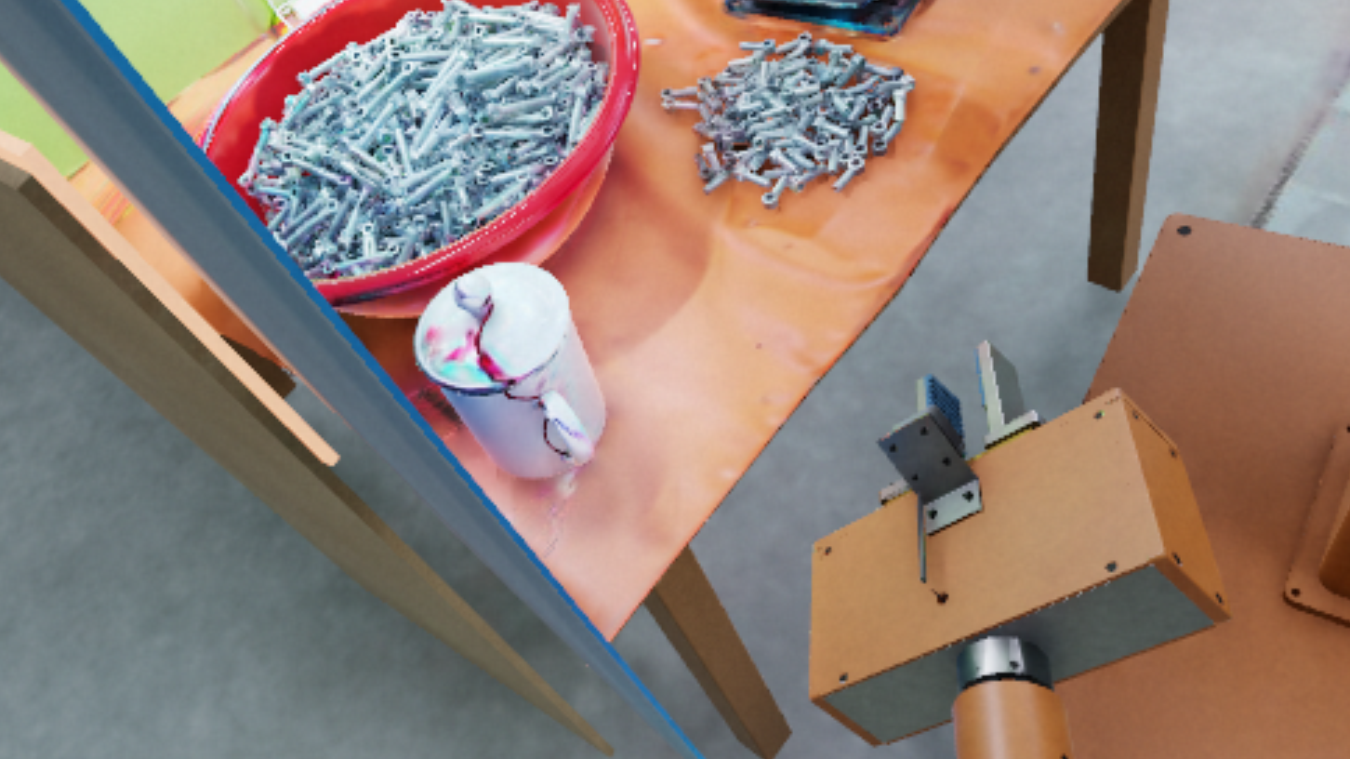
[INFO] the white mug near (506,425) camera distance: 619 millimetres
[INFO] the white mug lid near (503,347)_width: 64 millimetres
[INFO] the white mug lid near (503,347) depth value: 591 millimetres
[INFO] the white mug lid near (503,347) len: 91 millimetres
